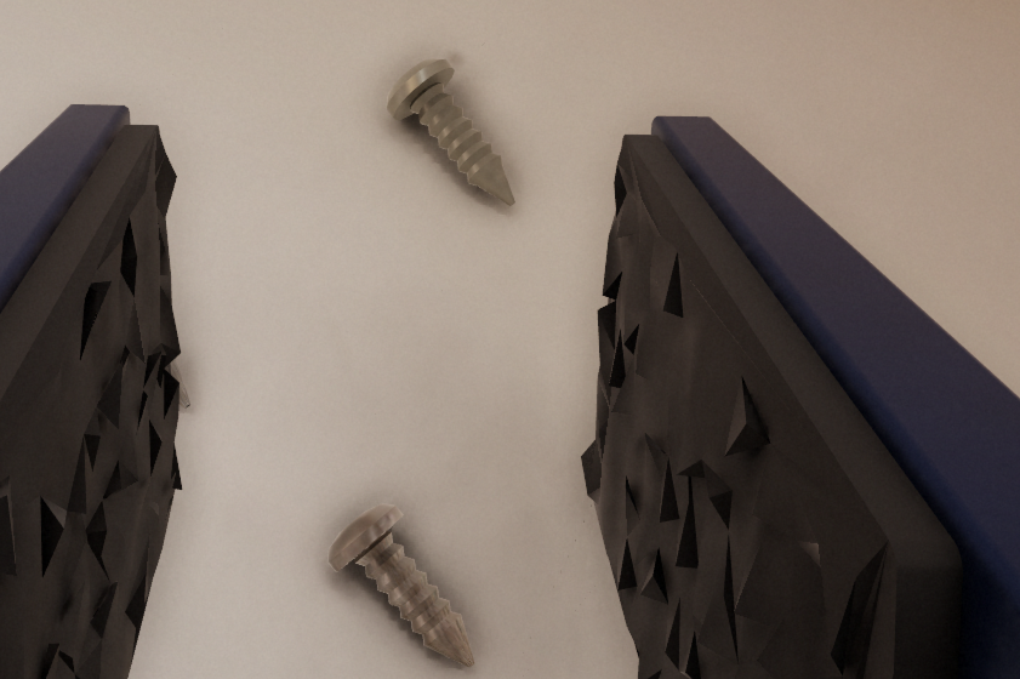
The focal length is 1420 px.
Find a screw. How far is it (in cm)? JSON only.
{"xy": [351, 545], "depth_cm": 10.9}
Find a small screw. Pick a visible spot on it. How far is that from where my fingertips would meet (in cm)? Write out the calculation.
Where the fingertips would meet: pixel (388, 317), depth ~ 9.2 cm
Small screw: pixel (422, 83), depth ~ 12.4 cm
Forward = object depth - fingertip depth = 12.4 - 9.2 = 3.2 cm
Right of the fingertips ~ 0.3 cm
Down from the fingertips ~ -2.2 cm
Distance = sqrt(forward**2 + right**2 + down**2) = sqrt(3.2**2 + 0.3**2 + (-2.2)**2) = 3.9 cm
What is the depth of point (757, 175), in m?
0.076
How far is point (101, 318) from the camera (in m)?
0.065
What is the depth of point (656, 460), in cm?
7.3
